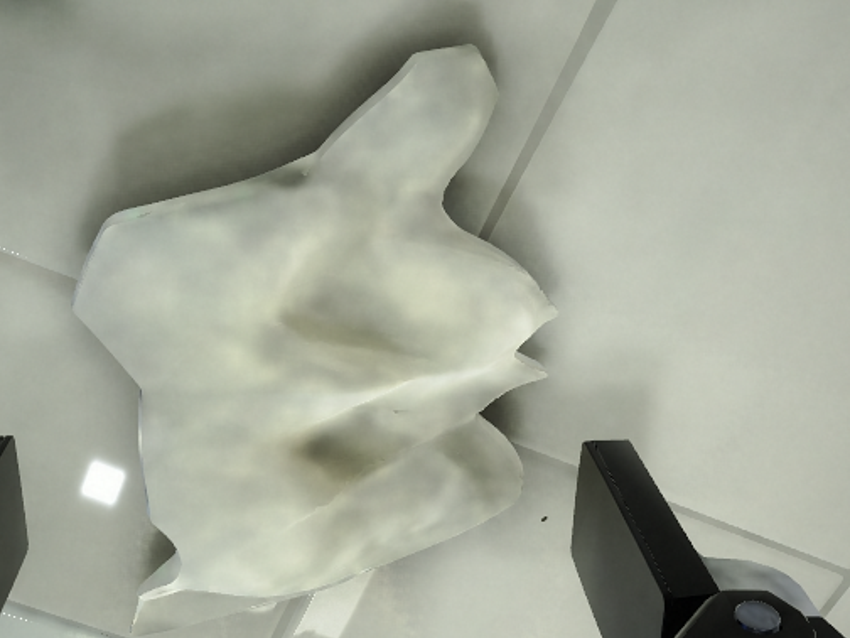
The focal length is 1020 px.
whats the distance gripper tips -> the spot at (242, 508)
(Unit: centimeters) 2.9
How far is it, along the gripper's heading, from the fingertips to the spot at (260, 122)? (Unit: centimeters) 4.1
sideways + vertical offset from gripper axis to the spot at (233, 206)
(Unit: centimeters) 1.1 to the left, 3.4 up
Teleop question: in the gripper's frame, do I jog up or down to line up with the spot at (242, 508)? down
